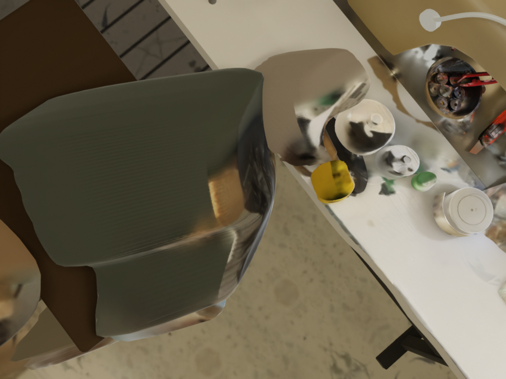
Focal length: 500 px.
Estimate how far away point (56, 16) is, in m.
1.034
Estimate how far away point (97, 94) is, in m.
0.917
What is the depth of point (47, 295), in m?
0.969
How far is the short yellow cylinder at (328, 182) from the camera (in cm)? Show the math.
True size ~ 6.1 cm
Endpoints: (314, 189), (350, 174)
Size in the image = sqrt((350 - 314)**2 + (189 - 174)**2) = 39 px
Depth = focal length * true size / size in the image = 500 * 6.1 / 39 = 78.2 cm
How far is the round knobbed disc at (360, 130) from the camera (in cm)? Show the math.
True size ~ 9.6 cm
Endpoints: (340, 142), (391, 113)
Size in the image = sqrt((391 - 340)**2 + (142 - 113)**2) = 59 px
Depth = focal length * true size / size in the image = 500 * 9.6 / 59 = 81.4 cm
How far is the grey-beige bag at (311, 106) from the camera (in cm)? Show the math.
True size ~ 16.8 cm
Endpoints: (262, 115), (364, 97)
Size in the image = sqrt((364 - 262)**2 + (115 - 97)**2) = 104 px
Depth = focal length * true size / size in the image = 500 * 16.8 / 104 = 80.8 cm
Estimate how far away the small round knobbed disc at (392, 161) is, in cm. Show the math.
True size ~ 7.0 cm
Endpoints: (376, 164), (418, 158)
Size in the image = sqrt((418 - 376)**2 + (164 - 158)**2) = 42 px
Depth = focal length * true size / size in the image = 500 * 7.0 / 42 = 83.3 cm
